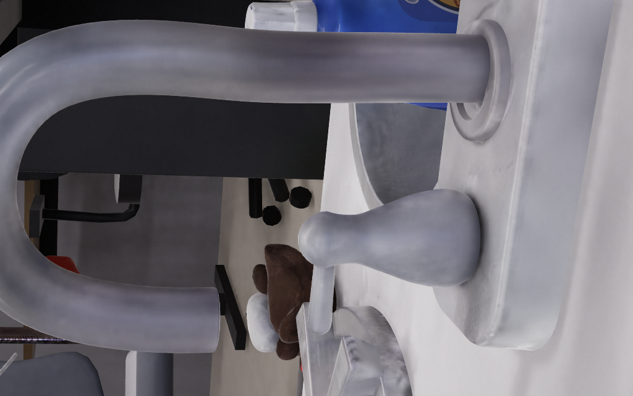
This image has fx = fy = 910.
Between the surface at (165, 138) and the faucet handle at (431, 226), which is further from where the shot was taken? Reply in plain English. -> Depth comparison of the faucet handle at (431, 226) and the surface at (165, 138): the farther is the surface at (165, 138).
Range to the tap spout at (327, 73)? I need it in inches. A rough figure will do. Reply in plain English. -> The camera is separated from the tap spout at (327, 73) by 9 inches.
how far past the surface at (435, 262) is the surface at (185, 130), depth-wise
I need it in inches. A rough figure will do. Reply in plain English. -> Depth-wise, the surface at (185, 130) exceeds the surface at (435, 262) by 17 inches.
Estimate how far from the lens the surface at (169, 25) is. I need it in inches. A rough figure will do. Reply in plain English. -> The camera's distance to the surface at (169, 25) comes out to 9 inches.
distance camera the surface at (601, 387)
I need it in inches. A rough figure will do. Reply in plain English. -> The surface at (601, 387) appears at a camera distance of 9 inches.
